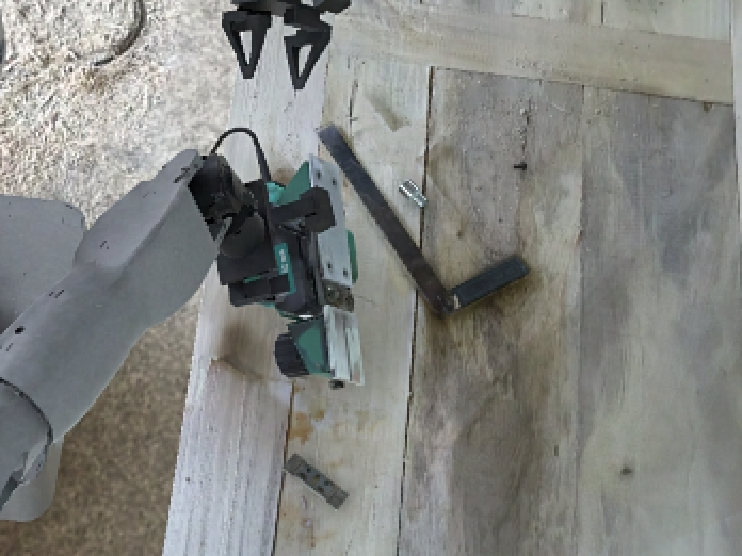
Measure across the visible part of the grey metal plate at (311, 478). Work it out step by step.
Real size ≈ 8.1 cm
Endpoints: (288, 460), (342, 502)
Size in pixels = sqrt((342 - 288)^2 + (502 - 460)^2) = 68 px
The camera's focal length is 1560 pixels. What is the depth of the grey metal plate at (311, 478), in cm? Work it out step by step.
Distance from the camera = focal length * real size / size in pixels = 1560 * 8.1 / 68 = 185.8 cm
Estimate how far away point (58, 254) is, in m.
2.607
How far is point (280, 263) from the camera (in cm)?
185.0
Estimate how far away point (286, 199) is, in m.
1.909
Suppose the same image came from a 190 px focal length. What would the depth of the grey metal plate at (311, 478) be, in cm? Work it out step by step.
Distance from the camera = focal length * real size / size in pixels = 190 * 8.1 / 68 = 22.6 cm
